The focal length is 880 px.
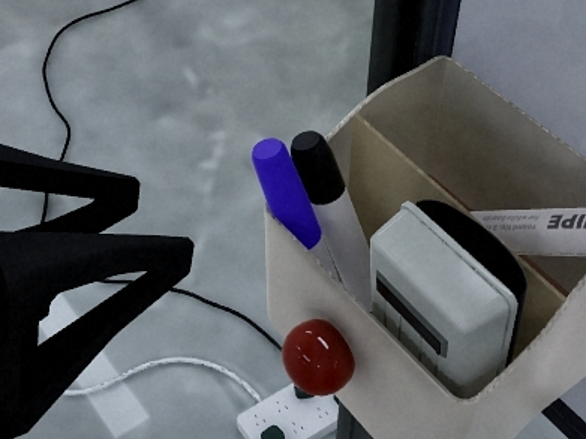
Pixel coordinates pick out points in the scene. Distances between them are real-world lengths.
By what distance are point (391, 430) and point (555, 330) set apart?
0.270 ft

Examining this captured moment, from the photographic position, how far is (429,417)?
1.040 feet

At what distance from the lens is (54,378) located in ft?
0.889

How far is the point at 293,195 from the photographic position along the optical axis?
1.134ft

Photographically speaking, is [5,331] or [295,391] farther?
[295,391]

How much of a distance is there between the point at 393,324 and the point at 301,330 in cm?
3.9

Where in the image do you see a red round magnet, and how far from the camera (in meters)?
(312,364), 0.336 meters

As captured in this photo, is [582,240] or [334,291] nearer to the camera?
[582,240]

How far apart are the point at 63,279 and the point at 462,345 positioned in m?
0.126

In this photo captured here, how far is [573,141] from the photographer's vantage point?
1.121ft

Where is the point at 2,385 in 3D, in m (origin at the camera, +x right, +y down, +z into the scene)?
(-0.082, 0.047, 0.250)

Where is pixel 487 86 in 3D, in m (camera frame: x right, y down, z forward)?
(0.081, -0.056, 0.365)

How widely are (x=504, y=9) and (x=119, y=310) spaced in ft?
0.605

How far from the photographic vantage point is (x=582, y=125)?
33.3 cm

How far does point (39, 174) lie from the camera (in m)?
0.290

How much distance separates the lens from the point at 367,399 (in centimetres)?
35.7

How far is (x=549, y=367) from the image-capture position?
342 millimetres

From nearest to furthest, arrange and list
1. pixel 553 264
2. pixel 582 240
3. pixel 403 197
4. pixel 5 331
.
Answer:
pixel 5 331 < pixel 582 240 < pixel 403 197 < pixel 553 264
